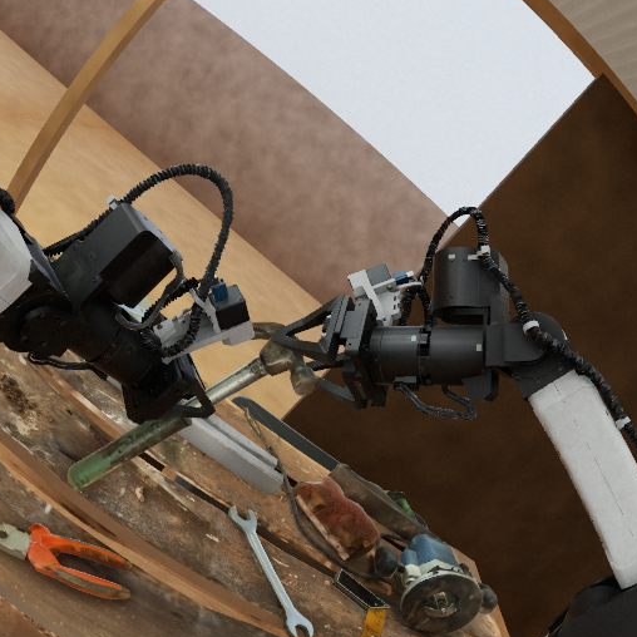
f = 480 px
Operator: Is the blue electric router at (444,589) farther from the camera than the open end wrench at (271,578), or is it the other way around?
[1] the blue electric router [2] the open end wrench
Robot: 1
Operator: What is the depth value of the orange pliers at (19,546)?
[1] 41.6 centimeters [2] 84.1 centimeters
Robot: 1
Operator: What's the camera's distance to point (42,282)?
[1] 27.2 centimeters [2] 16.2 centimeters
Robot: 1
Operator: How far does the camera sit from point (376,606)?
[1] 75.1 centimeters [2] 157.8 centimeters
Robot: 1
